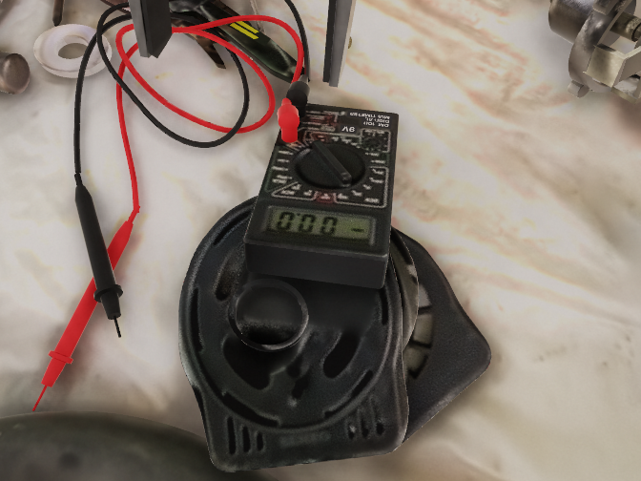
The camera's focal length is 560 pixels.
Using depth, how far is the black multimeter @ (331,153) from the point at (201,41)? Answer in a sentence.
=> My estimate is 5.6 inches.
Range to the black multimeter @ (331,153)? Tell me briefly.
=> Maybe 11.8 inches.
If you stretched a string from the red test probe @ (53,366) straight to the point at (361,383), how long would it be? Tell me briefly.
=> Around 6.6 inches, point to point.
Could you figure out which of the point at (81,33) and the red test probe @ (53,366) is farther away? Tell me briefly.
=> Looks like the point at (81,33).
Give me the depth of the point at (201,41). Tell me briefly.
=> Maybe 14.8 inches.
